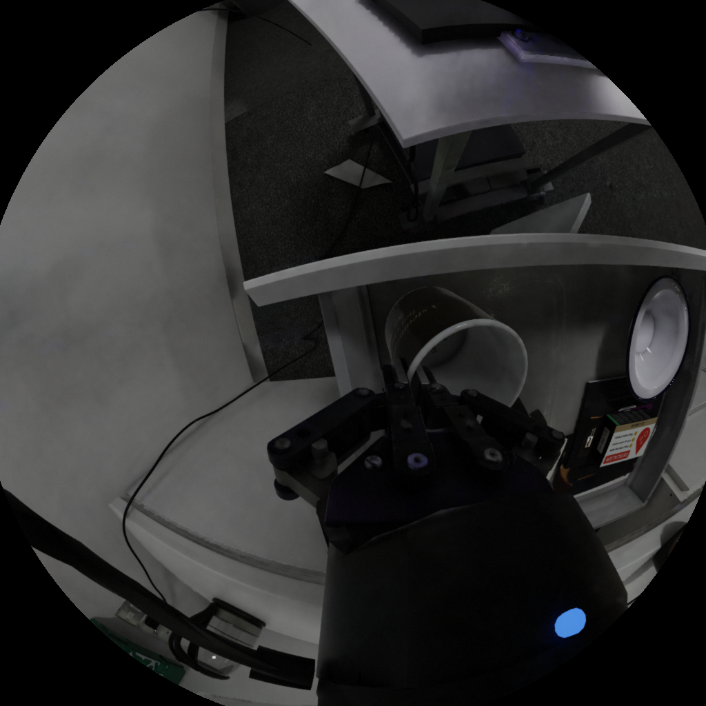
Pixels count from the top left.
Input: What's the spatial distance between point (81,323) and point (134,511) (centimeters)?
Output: 45.4 cm
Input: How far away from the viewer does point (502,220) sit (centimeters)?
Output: 76.0 cm
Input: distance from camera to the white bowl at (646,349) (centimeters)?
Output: 19.9 cm
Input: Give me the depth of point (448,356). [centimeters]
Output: 24.5 cm
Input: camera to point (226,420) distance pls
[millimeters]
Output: 763 mm
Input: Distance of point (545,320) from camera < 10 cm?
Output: no
